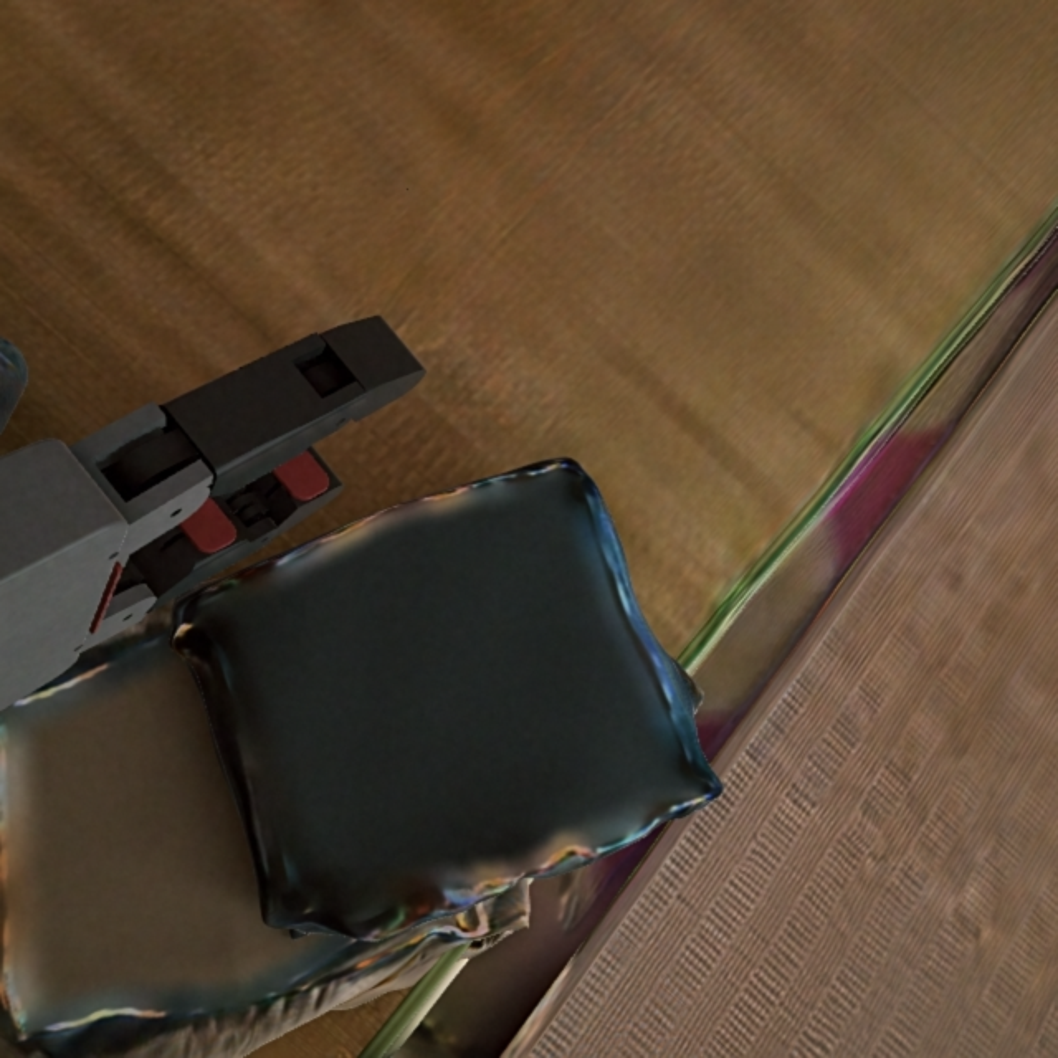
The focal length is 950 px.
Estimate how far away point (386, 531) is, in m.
0.61
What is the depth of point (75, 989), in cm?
55.2
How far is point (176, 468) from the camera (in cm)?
40.8
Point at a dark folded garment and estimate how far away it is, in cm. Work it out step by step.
Location: (427, 789)
Endpoints: (226, 784), (649, 625)
Apparent size = √((649 - 226)² + (784 - 625)²) = 452 px
Actual size ≈ 28.9 cm
Depth = focal length · actual size / apparent size = 950 · 28.9 / 452 = 60.7 cm
